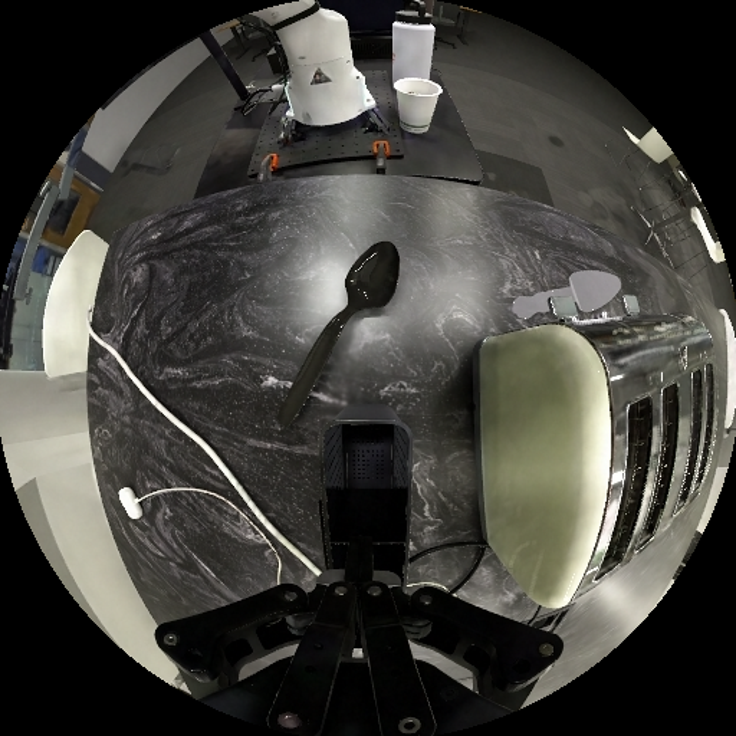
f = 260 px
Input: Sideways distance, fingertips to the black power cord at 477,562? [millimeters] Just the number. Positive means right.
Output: 148
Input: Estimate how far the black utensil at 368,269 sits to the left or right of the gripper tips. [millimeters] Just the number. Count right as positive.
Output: 5
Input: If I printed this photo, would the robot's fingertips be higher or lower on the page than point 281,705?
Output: higher
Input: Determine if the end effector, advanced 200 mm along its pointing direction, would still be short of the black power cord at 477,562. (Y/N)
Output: N
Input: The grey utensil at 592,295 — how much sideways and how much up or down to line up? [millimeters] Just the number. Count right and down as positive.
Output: [322, -202]
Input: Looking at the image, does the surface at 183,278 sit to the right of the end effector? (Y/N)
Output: N
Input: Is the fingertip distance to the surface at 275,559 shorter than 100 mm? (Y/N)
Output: N
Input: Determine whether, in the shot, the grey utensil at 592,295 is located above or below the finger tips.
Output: above
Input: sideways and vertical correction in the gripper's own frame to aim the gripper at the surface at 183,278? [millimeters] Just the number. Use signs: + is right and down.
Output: [-260, -229]
